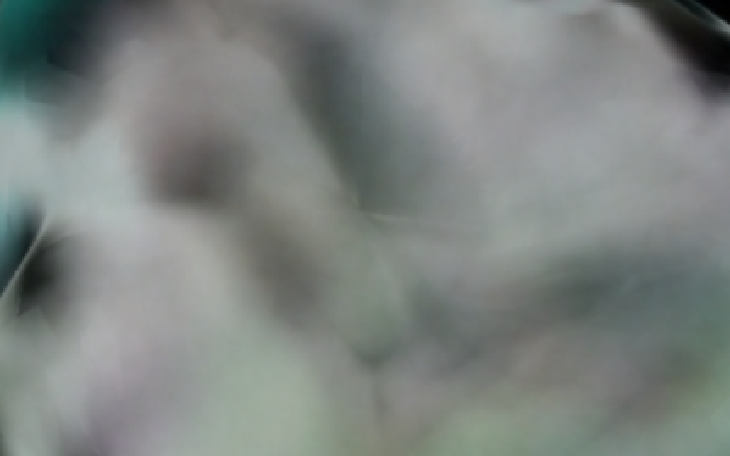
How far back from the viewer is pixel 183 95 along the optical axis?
0.69 m

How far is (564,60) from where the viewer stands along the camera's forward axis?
0.68 meters

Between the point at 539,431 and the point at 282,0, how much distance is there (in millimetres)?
69

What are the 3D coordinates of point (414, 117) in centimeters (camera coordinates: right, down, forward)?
(0.7, -1.5, 67.8)

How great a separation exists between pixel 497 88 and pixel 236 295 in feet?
0.15

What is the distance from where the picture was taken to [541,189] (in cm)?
67.6

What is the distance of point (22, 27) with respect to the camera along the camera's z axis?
2.309 ft

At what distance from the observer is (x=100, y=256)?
0.68 metres

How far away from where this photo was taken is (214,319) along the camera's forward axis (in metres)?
0.67

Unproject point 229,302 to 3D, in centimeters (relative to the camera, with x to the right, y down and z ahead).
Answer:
(-1.8, 1.0, 67.3)

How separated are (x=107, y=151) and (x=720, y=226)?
8.4 cm

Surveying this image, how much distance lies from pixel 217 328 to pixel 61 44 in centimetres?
5.1

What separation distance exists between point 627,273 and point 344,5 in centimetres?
5.3

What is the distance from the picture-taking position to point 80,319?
2.227ft

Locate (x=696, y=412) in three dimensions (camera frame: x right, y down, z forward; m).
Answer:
(0.044, 0.024, 0.670)

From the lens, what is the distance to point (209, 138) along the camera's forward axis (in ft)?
2.25

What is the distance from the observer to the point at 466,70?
2.224 ft
